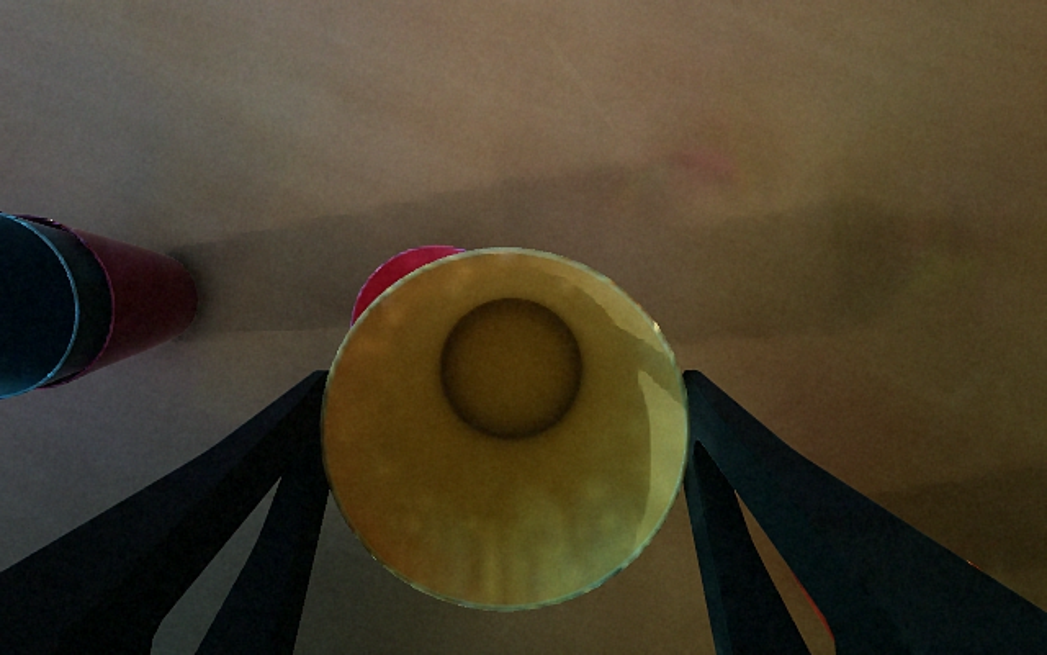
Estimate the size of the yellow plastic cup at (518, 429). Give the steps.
True span ≈ 7.8 cm
Edges: (320, 429), (689, 429)
Span in the image = 689 - 320 = 369 px
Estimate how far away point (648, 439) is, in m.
0.13
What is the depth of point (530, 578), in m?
0.12
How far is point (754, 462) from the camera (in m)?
0.08
